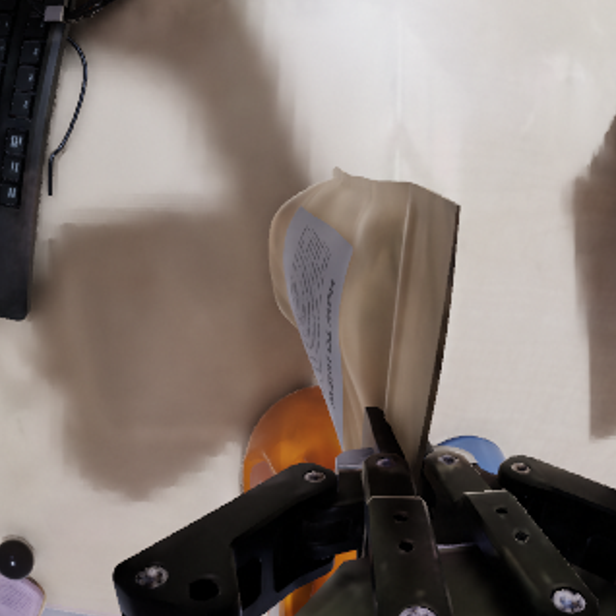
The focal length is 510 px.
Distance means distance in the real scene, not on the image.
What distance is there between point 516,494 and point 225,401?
0.330 metres

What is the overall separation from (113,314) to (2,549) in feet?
1.026

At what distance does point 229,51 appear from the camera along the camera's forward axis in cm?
32.0

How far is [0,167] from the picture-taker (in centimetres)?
31.4

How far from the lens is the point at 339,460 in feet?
0.434

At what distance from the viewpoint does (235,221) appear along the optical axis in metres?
0.365

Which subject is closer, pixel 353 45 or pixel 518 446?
pixel 353 45

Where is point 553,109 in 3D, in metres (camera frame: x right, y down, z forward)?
(0.188, -0.157, 0.343)

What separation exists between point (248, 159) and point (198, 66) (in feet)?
0.251

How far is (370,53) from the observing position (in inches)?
12.83

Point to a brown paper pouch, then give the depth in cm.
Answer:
(357,281), 16.6 cm

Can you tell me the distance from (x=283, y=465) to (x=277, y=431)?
38 mm

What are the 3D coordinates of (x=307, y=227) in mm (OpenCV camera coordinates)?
(0, -41, 257)

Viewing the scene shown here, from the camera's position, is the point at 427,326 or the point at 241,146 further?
the point at 241,146

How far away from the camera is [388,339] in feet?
0.491

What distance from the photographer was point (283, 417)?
15.36 inches

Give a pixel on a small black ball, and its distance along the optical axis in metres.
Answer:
[18,556], 0.438 metres

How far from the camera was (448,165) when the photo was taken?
0.358m

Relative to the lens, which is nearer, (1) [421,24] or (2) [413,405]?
(2) [413,405]
